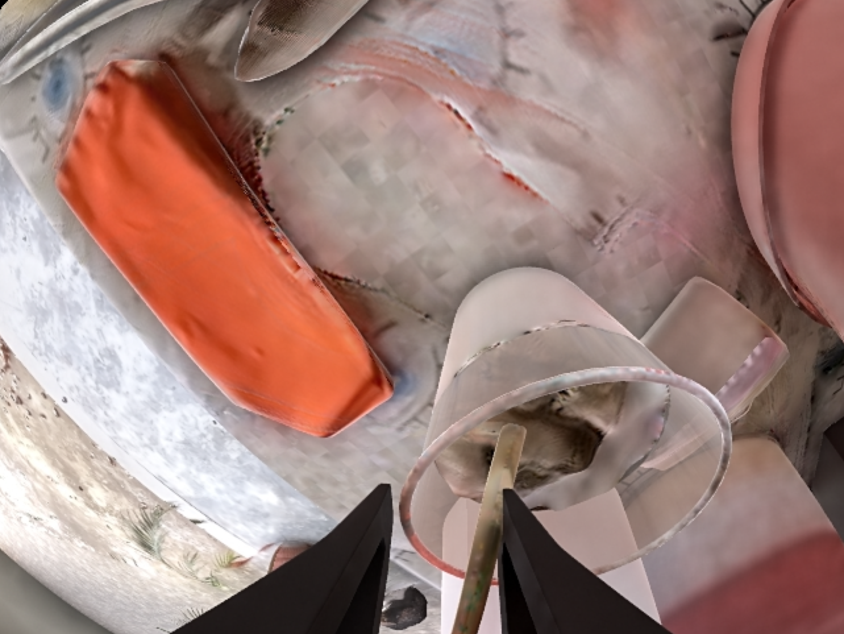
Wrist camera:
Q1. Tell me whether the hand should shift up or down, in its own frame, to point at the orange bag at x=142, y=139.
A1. It's up.

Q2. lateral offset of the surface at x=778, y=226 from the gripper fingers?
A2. Approximately 13.5 centimeters right.

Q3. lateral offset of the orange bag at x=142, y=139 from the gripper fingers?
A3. Approximately 12.5 centimeters left.

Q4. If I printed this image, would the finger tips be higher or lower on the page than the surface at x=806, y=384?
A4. The finger tips are lower in the image.

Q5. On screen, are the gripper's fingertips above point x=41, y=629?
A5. Yes.

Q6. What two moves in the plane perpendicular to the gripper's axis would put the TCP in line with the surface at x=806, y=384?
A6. Go 25.1 centimeters right and 2.1 centimeters down.

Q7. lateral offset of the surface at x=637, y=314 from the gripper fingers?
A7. Approximately 9.0 centimeters right.

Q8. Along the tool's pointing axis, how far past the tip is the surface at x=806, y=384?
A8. Roughly 10.6 centimeters ahead of the tips.

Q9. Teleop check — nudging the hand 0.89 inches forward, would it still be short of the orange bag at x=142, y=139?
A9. Yes

